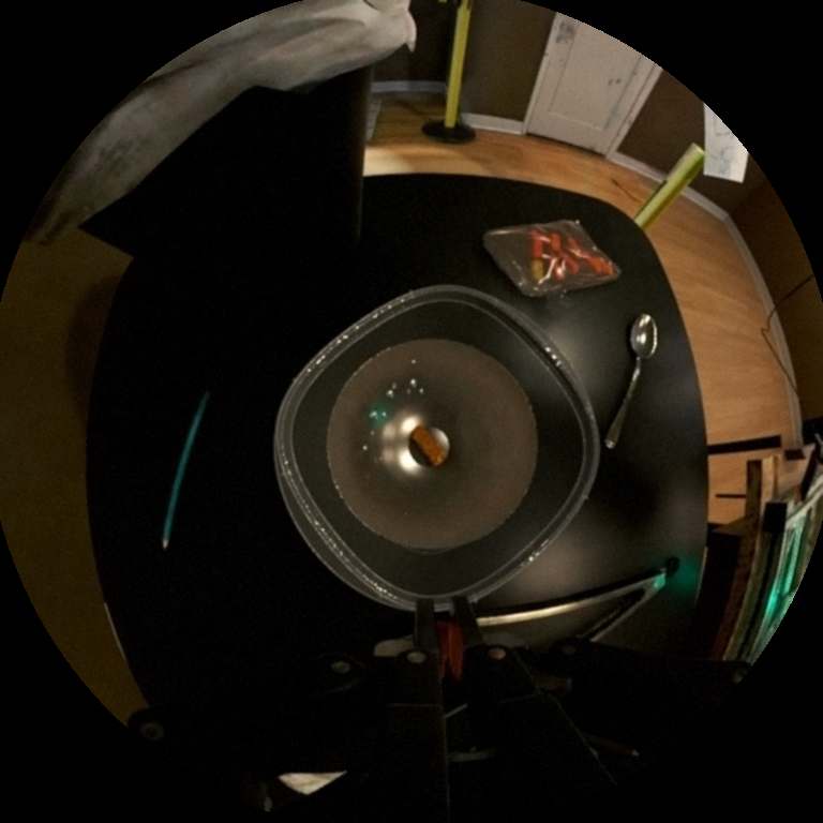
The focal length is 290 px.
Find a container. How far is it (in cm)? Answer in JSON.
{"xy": [494, 408], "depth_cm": 19.7}
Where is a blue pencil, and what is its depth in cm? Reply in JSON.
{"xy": [175, 490], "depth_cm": 20.8}
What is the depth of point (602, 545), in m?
0.207
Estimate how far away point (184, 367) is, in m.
0.235
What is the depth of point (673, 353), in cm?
23.9
